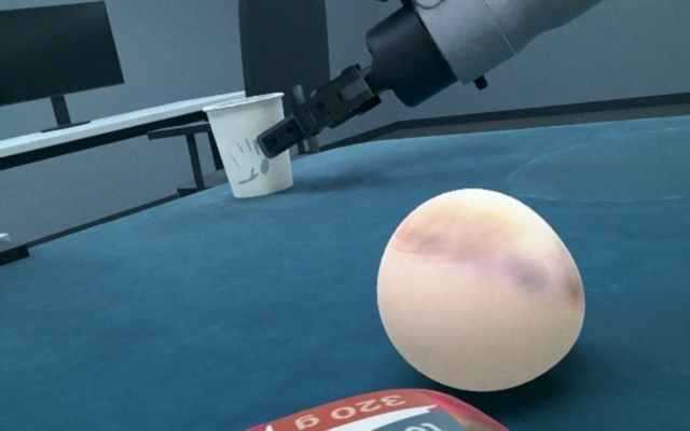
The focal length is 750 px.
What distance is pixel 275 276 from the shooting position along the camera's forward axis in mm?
394

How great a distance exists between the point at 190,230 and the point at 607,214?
0.995 ft

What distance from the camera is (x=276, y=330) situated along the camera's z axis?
31.4 cm

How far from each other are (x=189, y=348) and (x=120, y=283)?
14.5 cm

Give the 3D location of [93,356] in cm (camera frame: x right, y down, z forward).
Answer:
(-11.0, 6.1, 32.6)

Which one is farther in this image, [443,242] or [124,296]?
[124,296]

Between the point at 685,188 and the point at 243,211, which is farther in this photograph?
the point at 243,211

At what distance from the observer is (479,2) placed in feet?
1.818

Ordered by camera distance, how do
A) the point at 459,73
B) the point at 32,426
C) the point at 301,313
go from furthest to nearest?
the point at 459,73 → the point at 301,313 → the point at 32,426

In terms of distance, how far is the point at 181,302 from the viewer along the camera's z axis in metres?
0.380

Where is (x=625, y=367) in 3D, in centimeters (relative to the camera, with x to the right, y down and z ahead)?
(8.5, 4.6, 22.6)

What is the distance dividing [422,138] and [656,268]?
1.692ft

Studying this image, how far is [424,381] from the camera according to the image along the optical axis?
24.2 centimetres

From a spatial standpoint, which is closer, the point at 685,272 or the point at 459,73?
the point at 685,272

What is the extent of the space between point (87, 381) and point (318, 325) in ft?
0.310

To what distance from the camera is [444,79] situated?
0.593 m

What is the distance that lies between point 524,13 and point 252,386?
399 millimetres

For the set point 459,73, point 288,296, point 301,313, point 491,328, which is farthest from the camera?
point 459,73

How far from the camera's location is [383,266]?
220 millimetres

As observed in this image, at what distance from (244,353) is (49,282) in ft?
0.772

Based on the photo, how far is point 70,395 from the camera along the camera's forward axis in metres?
0.287

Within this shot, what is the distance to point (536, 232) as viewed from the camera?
205mm

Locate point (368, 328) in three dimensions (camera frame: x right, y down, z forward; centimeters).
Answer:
(0.9, 4.5, 29.7)
